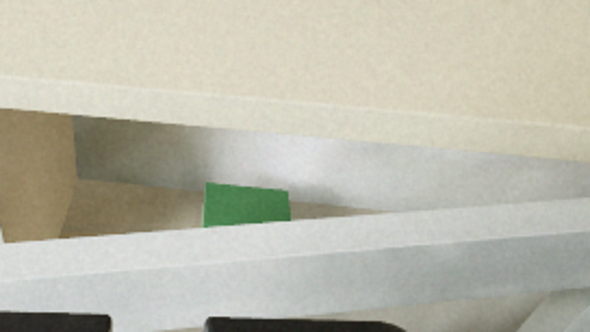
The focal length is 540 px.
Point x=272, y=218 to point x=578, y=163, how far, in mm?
154 mm
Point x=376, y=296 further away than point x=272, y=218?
nope
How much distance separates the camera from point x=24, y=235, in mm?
192 mm
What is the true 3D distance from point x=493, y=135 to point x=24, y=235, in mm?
161 mm
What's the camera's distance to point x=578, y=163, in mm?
302 mm
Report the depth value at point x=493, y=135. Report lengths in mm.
147 mm
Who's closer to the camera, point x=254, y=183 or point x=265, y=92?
point x=265, y=92
